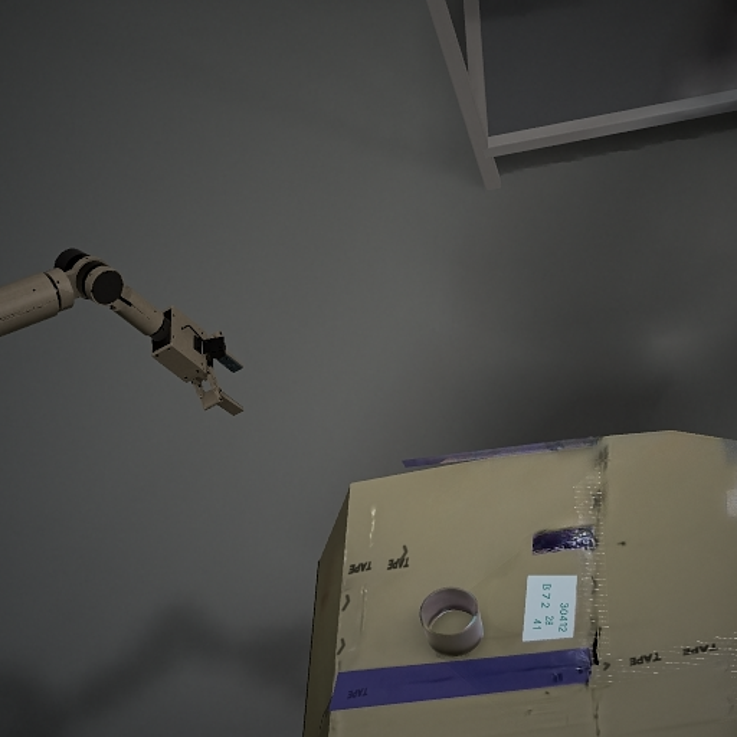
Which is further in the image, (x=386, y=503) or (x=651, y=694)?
(x=386, y=503)

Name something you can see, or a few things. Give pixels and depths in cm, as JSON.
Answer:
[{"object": "pale empty tape ring", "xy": [465, 641], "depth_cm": 419.7}]

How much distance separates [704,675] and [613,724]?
0.146 m

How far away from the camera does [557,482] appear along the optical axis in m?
4.371

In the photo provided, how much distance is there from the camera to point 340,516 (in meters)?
4.502

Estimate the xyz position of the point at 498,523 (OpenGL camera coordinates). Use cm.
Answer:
(19.4, -23.1, -435.2)

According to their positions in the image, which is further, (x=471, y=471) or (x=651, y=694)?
(x=471, y=471)

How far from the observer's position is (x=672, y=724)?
13.346 feet

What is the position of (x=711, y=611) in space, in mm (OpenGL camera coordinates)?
(490, -346, -4167)

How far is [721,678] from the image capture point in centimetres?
409.4

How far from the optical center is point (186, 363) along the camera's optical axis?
4374mm

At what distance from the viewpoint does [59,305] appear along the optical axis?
14.155 feet

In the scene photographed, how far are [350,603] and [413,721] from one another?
0.237 m

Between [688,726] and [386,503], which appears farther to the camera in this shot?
[386,503]

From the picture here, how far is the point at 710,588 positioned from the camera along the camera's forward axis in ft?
13.750

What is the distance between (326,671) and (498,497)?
367mm

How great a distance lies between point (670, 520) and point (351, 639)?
0.499m

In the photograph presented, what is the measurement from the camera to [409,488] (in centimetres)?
443.2
